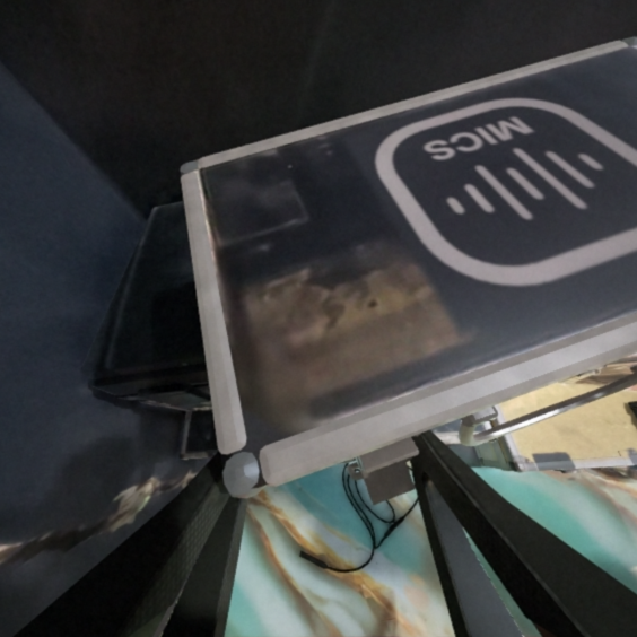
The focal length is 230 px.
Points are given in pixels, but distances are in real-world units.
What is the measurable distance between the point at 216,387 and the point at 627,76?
0.241 metres

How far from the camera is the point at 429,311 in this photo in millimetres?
75

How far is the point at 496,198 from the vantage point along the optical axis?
97 millimetres

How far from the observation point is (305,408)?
0.203ft

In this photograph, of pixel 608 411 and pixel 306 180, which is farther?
pixel 608 411

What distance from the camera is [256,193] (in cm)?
10.5

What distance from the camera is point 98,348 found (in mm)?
199

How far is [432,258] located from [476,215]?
2.8 centimetres

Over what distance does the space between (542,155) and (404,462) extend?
138 millimetres

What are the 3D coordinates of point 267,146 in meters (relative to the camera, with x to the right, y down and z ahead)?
(-0.027, -0.085, 0.121)

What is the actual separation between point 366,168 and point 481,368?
0.094 metres

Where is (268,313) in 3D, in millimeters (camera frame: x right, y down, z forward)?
(-18, -1, 76)

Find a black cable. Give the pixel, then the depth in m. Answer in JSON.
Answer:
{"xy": [375, 547], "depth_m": 0.347}

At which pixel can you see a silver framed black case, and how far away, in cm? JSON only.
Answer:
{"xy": [416, 302], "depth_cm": 7.6}

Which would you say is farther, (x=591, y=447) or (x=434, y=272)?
(x=591, y=447)

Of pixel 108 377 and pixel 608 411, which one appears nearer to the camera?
pixel 108 377

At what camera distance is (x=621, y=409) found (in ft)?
1.148

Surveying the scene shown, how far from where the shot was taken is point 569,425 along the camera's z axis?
344 millimetres

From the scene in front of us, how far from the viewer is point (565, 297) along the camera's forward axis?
0.246ft
